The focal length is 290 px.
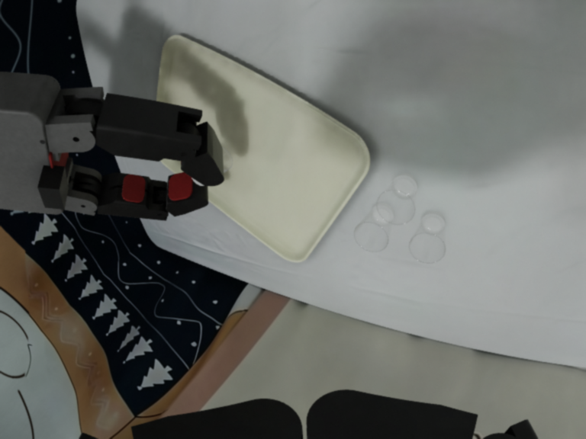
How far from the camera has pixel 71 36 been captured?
382 millimetres

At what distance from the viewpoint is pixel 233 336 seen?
42.5cm

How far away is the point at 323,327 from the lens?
409 mm

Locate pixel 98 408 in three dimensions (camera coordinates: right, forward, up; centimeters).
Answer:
(-31.5, 33.3, -30.5)

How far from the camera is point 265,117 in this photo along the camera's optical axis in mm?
295

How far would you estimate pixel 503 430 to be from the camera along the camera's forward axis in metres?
0.222

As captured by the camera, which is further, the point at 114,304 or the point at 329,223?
the point at 114,304

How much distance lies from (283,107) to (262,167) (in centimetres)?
8.1

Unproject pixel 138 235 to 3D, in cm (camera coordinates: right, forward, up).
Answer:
(-35.7, 61.7, -3.6)

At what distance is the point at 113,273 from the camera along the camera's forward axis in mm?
562

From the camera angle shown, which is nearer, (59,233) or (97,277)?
(59,233)

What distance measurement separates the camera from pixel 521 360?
11.20 inches

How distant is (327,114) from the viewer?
0.817ft

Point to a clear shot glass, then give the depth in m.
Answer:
[405, 191], 0.219 m

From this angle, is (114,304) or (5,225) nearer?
(5,225)

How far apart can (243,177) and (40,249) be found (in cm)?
45.2

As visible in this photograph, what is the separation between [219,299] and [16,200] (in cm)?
37.3

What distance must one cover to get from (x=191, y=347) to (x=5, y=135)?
1.357 ft
